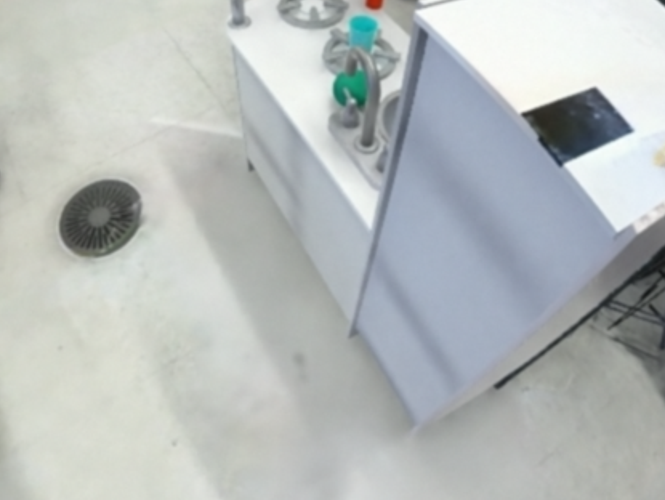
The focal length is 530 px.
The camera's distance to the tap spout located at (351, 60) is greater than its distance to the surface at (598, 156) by 39 centimetres.
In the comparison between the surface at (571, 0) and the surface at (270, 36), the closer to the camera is the surface at (571, 0).
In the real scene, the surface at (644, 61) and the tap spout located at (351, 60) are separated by 42 centimetres, point to point.
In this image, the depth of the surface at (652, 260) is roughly 89 centimetres.
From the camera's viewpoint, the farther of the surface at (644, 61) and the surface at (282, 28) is the surface at (282, 28).
